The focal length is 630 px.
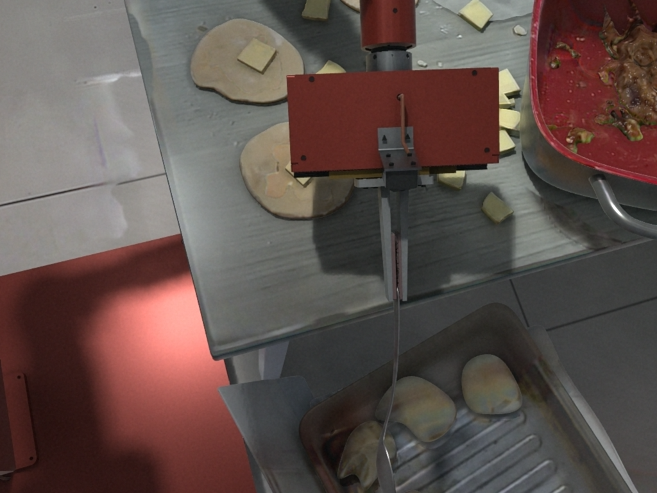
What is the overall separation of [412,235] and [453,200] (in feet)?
0.189

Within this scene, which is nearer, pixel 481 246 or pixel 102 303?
pixel 481 246

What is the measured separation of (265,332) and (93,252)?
3.644ft

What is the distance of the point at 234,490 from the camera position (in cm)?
115.2

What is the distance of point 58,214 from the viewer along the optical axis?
156.1 centimetres

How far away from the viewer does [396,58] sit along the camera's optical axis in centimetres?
48.2

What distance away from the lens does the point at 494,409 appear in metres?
0.789

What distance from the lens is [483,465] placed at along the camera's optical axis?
789 mm

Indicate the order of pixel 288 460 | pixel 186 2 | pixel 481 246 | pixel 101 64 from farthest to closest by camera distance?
pixel 101 64 > pixel 288 460 > pixel 186 2 > pixel 481 246

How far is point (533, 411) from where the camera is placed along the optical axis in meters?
0.817

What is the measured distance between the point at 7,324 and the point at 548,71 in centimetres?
105.5

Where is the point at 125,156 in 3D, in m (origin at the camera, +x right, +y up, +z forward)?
(-0.525, 0.233, 1.629)

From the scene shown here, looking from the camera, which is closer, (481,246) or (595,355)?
(481,246)

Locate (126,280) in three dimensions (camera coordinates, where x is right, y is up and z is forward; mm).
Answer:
(-402, -68, 1254)

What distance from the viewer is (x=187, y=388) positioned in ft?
3.939

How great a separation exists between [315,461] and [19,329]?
74.1cm

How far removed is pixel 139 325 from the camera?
122.9 centimetres
